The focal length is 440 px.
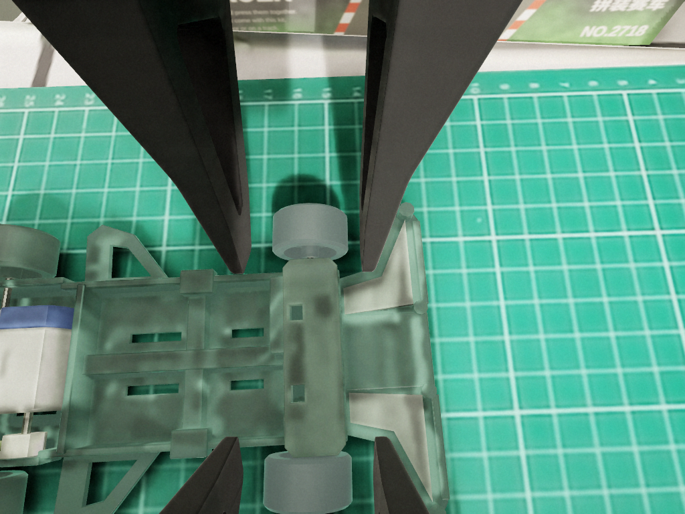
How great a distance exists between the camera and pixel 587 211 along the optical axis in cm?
13.8

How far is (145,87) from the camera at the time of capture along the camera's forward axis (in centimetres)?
7.3

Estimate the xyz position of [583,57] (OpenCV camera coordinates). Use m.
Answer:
(0.087, -0.072, 0.157)

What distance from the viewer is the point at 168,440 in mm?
115

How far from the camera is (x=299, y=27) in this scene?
0.181 m

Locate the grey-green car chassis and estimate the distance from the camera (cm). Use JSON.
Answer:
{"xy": [338, 369], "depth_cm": 10.8}

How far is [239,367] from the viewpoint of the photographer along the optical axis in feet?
0.378

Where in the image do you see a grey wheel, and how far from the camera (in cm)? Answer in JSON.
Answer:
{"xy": [316, 240], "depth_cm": 11.3}

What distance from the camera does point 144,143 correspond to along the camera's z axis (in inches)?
3.23

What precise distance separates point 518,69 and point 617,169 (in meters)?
0.048

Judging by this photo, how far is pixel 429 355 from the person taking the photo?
119 mm

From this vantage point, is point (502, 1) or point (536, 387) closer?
point (502, 1)

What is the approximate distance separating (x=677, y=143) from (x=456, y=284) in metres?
0.090

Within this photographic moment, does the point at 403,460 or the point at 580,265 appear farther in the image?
the point at 580,265

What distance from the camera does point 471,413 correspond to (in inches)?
4.74

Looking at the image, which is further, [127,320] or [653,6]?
[653,6]

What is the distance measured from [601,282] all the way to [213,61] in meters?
0.125

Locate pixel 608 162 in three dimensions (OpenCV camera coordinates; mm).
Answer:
(86, -31, 142)

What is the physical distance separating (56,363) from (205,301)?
0.124ft
